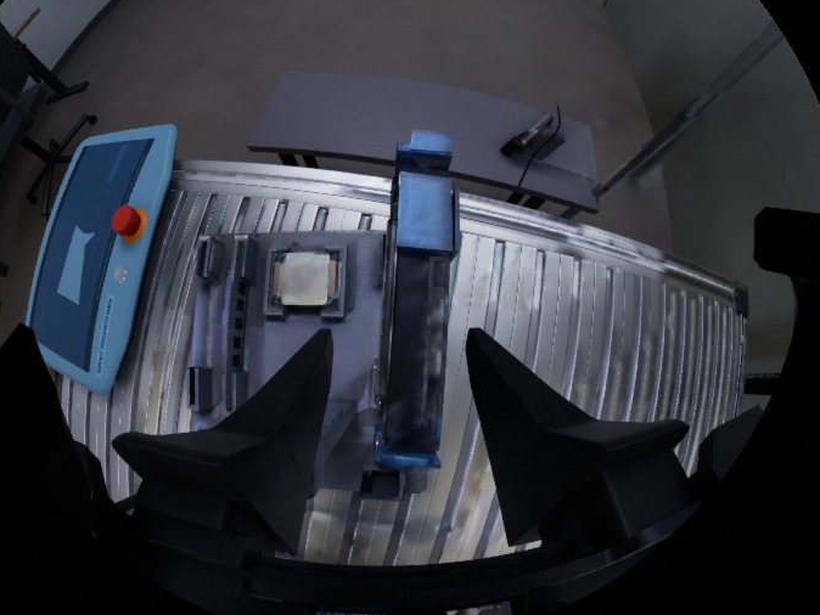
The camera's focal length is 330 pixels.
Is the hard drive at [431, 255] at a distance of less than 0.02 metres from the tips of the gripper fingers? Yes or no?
No.
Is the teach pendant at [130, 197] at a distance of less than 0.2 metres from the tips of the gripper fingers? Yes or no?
No.
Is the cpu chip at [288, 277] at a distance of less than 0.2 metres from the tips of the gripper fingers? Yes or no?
Yes.
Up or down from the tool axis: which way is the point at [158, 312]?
Down.
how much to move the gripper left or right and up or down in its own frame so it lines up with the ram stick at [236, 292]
Left by 0.121 metres, down by 0.049 metres.
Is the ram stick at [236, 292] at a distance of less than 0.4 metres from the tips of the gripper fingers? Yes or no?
Yes.
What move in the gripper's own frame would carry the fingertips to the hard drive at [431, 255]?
Right by 0.009 metres, up by 0.031 metres, forward by 0.005 metres.
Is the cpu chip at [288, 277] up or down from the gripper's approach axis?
Down.
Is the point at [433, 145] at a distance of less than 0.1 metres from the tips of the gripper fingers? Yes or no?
Yes.
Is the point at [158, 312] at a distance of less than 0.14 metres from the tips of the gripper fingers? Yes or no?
No.
